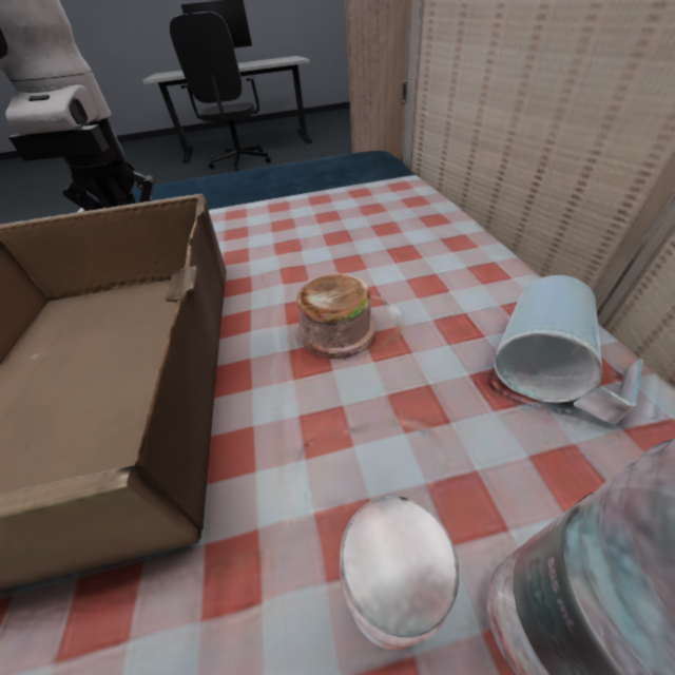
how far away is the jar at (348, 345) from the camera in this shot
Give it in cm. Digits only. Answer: 32.1
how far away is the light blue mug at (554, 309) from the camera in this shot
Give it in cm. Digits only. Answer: 25.3
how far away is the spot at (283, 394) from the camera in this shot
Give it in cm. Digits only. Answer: 29.8
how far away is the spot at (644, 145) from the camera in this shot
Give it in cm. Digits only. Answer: 42.3
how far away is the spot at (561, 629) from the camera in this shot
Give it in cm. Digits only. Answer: 10.7
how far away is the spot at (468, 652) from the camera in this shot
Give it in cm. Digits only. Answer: 17.0
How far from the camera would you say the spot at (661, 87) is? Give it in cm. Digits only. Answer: 38.9
